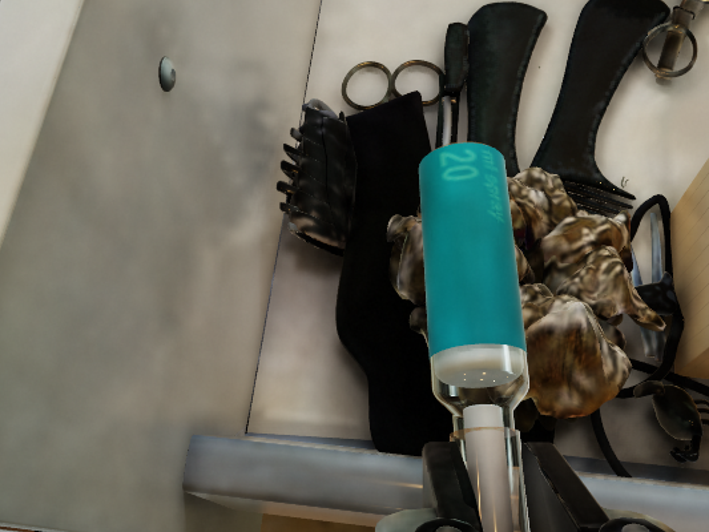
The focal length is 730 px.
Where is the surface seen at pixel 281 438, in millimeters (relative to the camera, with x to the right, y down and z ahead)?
(-29, 68, 290)

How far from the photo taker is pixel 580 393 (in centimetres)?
23.4

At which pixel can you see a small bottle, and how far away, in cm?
[475,314], 17.0 cm

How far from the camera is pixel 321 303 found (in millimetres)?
312

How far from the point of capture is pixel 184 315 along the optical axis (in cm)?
21.6

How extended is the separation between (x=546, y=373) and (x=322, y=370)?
0.101 metres

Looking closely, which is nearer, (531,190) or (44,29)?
(44,29)

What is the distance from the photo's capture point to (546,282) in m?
0.260

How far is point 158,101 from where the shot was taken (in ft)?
0.612

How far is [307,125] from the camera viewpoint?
301mm

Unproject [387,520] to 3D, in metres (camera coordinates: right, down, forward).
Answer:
(0.006, 0.047, 0.135)

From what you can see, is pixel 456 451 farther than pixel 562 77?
No

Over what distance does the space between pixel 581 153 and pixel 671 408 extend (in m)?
0.118

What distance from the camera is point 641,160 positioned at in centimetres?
32.6

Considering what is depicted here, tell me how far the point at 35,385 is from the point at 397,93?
0.246 m

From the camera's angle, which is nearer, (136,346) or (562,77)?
(136,346)

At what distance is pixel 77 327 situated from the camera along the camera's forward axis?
6.07 inches
